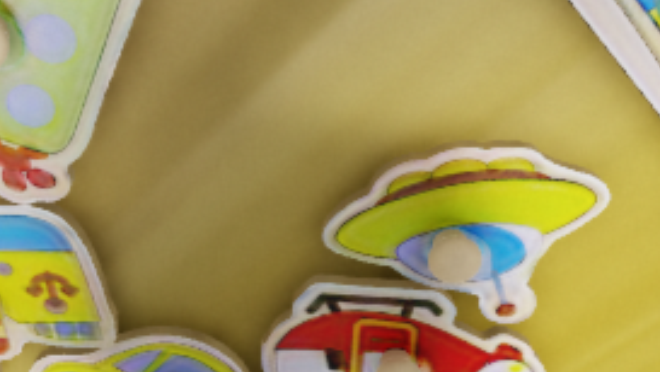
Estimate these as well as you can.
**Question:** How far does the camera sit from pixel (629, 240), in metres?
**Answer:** About 0.172 metres.

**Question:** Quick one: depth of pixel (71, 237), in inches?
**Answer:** About 6.4 inches.

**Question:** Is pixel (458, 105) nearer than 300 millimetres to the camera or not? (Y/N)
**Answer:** Y.

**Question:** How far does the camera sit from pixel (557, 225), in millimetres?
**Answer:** About 165 millimetres.

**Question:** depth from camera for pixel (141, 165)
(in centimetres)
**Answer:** About 15.6 centimetres.

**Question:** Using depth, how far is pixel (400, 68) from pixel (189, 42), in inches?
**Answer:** About 1.7 inches.

